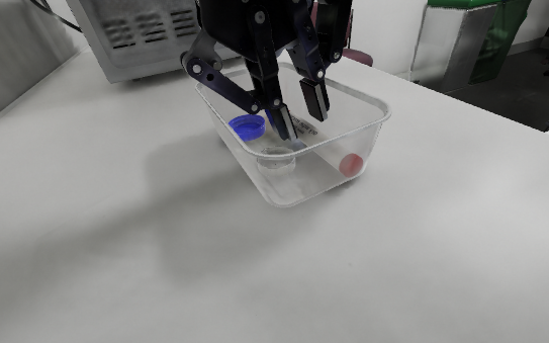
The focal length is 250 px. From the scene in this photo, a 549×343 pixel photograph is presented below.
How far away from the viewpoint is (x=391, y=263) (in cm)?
13.8

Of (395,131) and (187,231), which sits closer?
(187,231)

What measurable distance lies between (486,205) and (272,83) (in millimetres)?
163

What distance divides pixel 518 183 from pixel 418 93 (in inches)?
6.37

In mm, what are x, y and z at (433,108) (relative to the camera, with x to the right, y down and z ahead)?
(168, -66, 268)

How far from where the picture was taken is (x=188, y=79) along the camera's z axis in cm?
44.1

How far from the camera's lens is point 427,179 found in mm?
186

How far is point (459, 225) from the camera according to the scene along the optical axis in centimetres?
15.3

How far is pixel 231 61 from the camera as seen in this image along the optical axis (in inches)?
19.97

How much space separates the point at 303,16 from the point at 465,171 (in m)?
0.161

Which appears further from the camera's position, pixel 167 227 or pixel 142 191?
pixel 142 191

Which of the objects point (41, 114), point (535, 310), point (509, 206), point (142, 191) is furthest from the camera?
point (41, 114)

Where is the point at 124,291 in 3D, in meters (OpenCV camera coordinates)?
(-0.086, 0.069, 0.140)

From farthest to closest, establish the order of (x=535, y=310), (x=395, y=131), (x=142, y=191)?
(x=395, y=131) > (x=142, y=191) > (x=535, y=310)

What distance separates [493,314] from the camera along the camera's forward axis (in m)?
0.114

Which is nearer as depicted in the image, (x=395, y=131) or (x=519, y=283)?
(x=519, y=283)

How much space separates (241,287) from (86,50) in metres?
1.019

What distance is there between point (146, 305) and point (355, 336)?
0.108m

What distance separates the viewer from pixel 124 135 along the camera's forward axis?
0.295 m

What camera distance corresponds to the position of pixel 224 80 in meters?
0.161

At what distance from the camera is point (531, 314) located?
0.113 meters

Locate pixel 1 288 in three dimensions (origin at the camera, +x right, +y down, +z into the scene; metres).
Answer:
(-0.167, 0.072, 0.149)

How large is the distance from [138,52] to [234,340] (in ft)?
1.465
